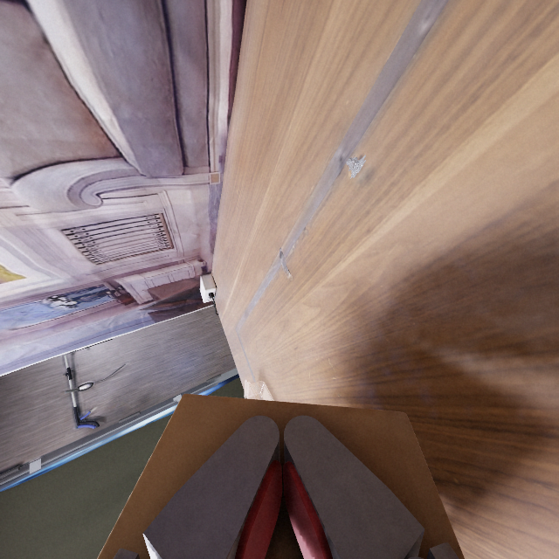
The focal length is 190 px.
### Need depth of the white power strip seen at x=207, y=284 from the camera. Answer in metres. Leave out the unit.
0.782

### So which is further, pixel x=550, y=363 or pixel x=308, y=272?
pixel x=308, y=272

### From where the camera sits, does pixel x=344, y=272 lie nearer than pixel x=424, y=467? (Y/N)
N

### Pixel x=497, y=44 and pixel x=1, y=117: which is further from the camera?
pixel x=1, y=117

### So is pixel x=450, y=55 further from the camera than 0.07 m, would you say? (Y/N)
Y

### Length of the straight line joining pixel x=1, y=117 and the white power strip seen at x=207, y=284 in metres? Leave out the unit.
0.582

